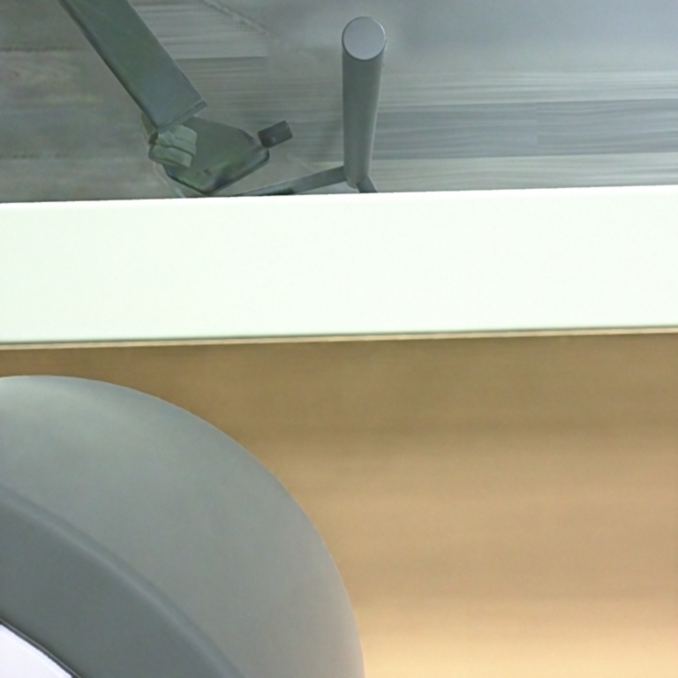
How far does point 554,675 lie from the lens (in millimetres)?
179

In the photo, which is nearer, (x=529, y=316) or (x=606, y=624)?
(x=529, y=316)

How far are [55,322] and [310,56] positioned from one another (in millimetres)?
936

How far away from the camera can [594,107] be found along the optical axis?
97.6cm

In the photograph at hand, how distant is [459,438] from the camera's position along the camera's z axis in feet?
0.59

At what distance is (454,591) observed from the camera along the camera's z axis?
179mm

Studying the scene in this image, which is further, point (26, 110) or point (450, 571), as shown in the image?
point (26, 110)

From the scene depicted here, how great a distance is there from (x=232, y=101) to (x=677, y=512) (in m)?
0.89

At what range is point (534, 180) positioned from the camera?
976 mm

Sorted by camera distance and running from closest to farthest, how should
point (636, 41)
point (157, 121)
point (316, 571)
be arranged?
point (316, 571) → point (157, 121) → point (636, 41)

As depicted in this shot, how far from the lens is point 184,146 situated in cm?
93.4

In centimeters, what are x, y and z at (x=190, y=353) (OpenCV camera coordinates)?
(-3.3, 0.3, 18.0)

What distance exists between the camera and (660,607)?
179 millimetres

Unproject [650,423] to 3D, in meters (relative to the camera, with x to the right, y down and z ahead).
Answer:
(0.069, 0.019, 0.179)

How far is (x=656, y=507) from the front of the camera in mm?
179

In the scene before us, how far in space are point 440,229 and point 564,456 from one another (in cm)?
9.0

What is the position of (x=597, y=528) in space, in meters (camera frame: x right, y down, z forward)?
(0.057, 0.042, 0.179)

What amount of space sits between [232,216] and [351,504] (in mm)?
91

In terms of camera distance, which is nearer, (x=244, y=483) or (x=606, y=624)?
(x=244, y=483)

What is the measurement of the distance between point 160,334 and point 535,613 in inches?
4.55

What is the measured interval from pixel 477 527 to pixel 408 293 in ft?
0.29

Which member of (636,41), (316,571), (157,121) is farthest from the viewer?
(636,41)

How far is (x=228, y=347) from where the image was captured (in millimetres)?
180
